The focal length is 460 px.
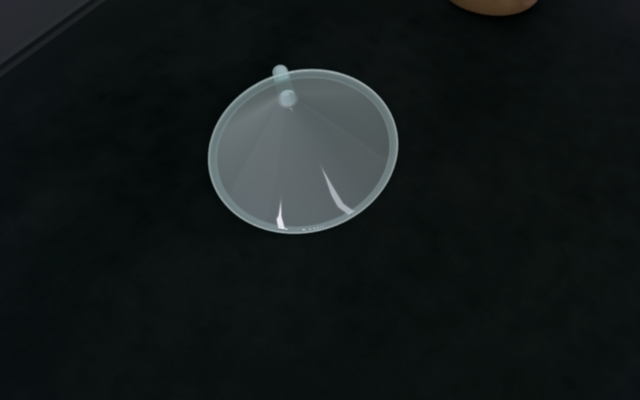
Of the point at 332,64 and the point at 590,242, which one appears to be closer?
the point at 590,242

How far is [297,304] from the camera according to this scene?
22.9 cm

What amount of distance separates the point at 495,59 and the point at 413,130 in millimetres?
89

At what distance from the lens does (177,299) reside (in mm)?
231

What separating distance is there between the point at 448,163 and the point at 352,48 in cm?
11.2

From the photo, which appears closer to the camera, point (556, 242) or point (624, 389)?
point (624, 389)

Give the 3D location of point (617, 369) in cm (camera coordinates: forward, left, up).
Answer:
(21.4, -13.7, -7.8)

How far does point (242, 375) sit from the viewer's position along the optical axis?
212 mm

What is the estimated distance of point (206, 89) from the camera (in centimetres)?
30.5

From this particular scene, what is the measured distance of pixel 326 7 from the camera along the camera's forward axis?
34.9cm

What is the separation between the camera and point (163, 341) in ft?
0.72

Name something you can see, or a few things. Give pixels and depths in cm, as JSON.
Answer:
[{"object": "funnel", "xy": [320, 122], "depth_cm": 26.4}]

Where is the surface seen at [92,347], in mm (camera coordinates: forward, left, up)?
(218, 107, -69)

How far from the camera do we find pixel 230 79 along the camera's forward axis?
1.016 feet

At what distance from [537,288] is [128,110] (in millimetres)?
260

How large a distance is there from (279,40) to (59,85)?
0.15 m

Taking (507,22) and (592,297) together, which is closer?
(592,297)

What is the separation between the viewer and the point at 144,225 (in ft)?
0.83
